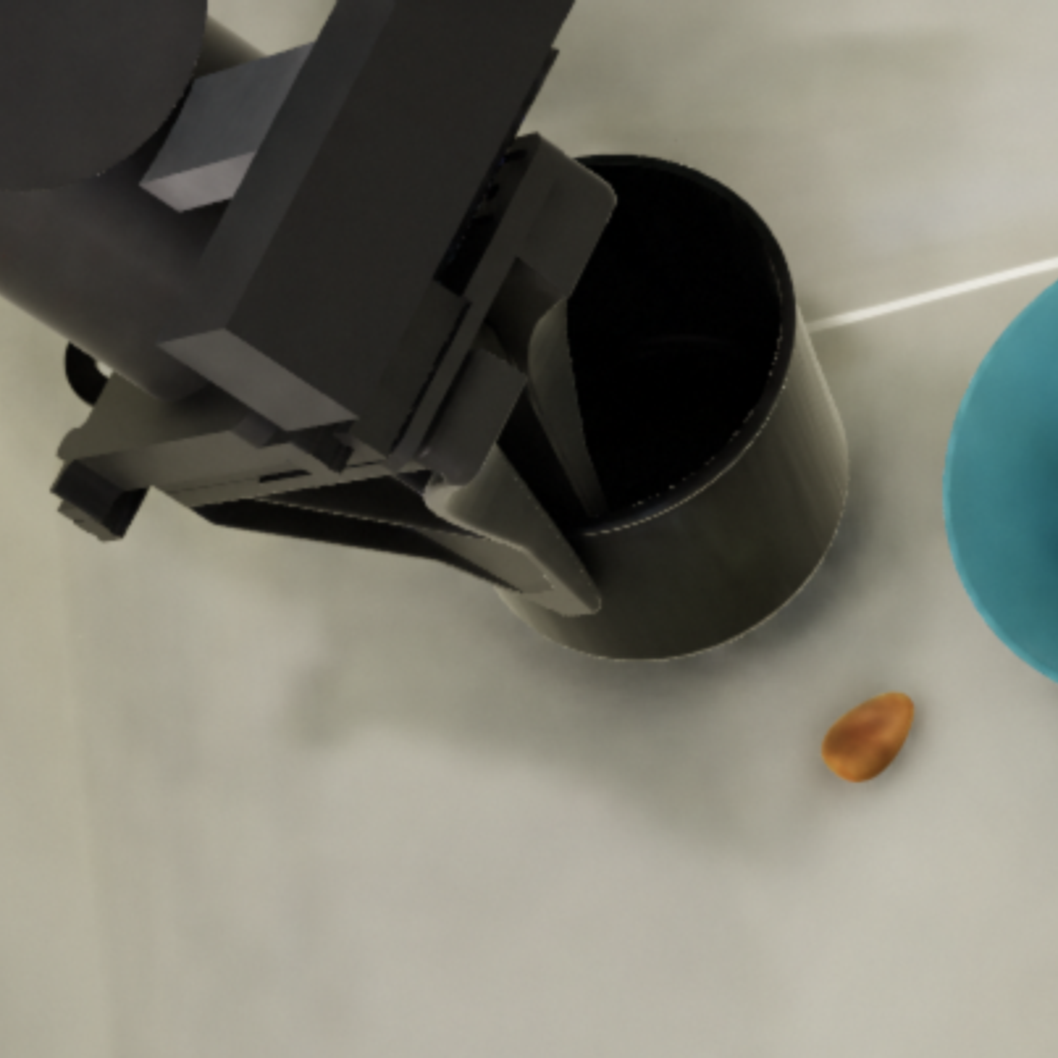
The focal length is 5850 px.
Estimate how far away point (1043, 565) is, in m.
1.034
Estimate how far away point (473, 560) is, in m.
1.028
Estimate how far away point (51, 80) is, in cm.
84.8
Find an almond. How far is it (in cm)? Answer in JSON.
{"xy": [857, 760], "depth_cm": 106.0}
